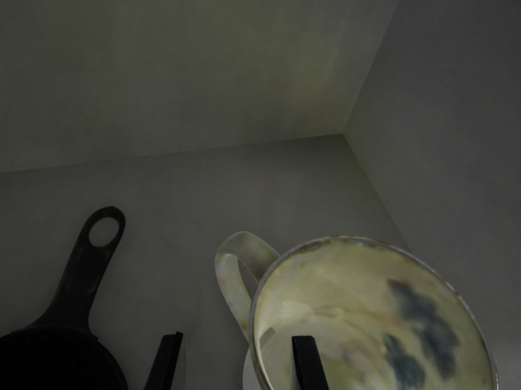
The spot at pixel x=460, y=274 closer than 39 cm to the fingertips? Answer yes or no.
yes
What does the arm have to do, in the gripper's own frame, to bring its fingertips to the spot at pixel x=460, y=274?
13.3 cm to the right, 3.4 cm down, 12.3 cm forward
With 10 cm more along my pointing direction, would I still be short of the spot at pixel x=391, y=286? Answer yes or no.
no
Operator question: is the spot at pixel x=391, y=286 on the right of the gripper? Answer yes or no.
yes
